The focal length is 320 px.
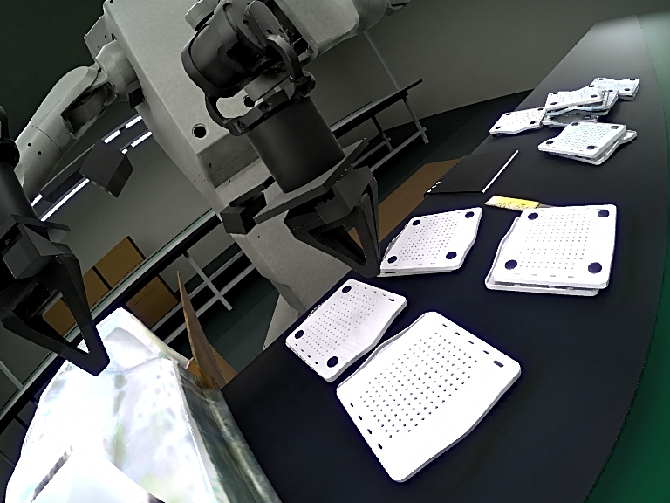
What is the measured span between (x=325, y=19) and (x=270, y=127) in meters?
0.12

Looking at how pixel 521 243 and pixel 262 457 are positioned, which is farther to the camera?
pixel 521 243

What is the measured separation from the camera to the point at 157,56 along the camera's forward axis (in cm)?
48.0

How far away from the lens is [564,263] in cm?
20.8

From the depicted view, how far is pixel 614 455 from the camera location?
4.05 inches

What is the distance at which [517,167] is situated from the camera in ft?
1.31

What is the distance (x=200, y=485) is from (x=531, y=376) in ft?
0.75

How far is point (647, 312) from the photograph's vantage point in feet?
0.46

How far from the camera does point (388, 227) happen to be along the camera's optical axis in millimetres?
2143

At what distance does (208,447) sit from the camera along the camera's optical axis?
213mm

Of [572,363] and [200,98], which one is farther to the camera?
[200,98]

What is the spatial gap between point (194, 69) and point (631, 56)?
42.41 inches

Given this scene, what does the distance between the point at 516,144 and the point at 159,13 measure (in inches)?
28.54

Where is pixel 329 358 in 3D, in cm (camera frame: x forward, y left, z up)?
(28.1, 0.5, -9.6)

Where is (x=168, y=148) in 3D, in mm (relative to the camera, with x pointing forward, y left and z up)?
(719, 421, 262)

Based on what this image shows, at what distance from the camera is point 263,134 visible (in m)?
0.21

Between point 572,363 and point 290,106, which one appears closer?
point 572,363
